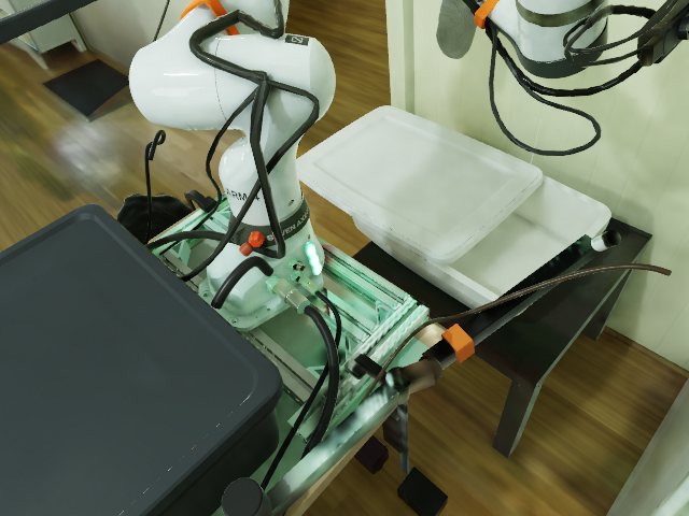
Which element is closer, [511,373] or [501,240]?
[511,373]

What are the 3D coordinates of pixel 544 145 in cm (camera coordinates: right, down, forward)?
(54.5, -30.7, 130.8)

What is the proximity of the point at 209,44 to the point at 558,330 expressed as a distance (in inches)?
35.97

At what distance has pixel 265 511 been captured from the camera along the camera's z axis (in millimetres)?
409

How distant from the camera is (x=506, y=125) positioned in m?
1.36

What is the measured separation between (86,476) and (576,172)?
4.180 feet

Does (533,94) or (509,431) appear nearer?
(533,94)

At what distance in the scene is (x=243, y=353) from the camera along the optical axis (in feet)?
1.87

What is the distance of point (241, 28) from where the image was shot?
24.46 inches

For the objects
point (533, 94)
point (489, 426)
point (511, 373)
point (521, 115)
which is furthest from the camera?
point (489, 426)

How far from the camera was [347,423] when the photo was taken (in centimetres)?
43.7

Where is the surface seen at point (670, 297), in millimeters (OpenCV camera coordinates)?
(890, 107, 1310)

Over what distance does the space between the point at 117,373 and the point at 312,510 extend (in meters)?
0.93

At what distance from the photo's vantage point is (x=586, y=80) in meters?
1.12

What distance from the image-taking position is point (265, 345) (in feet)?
2.43

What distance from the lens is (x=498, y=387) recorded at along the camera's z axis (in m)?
1.47

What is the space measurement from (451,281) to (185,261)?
55.7cm

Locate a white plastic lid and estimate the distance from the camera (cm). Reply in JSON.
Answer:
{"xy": [417, 174], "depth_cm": 126.3}
